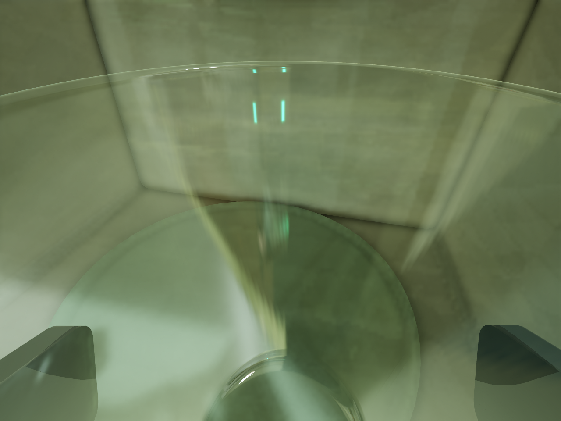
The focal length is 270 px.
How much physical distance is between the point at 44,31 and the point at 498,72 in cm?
31.6

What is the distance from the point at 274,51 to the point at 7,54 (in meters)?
0.17

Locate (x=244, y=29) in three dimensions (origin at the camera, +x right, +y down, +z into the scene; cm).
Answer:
(-2.7, -13.6, 20.4)

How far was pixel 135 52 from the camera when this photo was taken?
231 mm

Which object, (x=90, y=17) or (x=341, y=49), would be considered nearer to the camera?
(x=341, y=49)

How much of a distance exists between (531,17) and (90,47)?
0.32 m

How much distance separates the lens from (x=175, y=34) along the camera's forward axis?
216 millimetres

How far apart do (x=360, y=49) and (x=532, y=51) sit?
3.95 inches

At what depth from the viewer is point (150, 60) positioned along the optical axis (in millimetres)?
232

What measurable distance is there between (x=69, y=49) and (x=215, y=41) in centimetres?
11.3

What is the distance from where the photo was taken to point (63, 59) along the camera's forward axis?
0.21 metres

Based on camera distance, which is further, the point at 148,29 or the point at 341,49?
the point at 148,29

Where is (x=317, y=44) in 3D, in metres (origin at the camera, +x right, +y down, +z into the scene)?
(0.027, -0.122, 0.199)

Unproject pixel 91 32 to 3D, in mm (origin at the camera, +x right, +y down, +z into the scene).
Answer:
(-157, -148, 226)

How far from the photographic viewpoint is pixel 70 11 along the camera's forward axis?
20.7 cm

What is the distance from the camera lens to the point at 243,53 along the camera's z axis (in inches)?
8.40

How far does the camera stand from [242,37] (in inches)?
8.16

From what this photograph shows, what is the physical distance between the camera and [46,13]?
0.19 meters

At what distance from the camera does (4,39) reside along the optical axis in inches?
6.68

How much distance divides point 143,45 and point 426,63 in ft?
0.73
